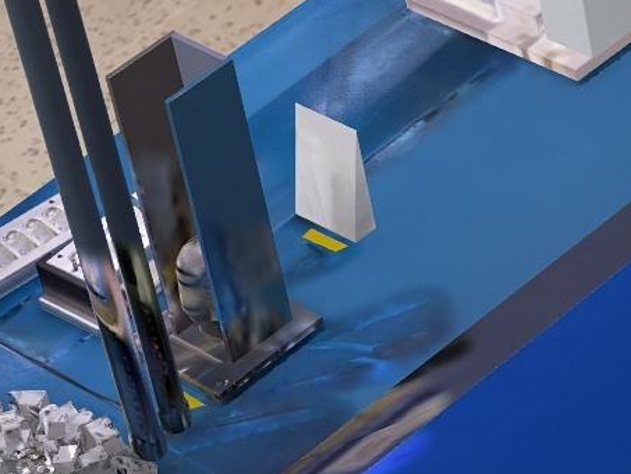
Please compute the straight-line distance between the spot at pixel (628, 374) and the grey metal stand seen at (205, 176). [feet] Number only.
1.4
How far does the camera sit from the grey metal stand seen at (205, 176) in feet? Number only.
11.1
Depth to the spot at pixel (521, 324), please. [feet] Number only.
11.5
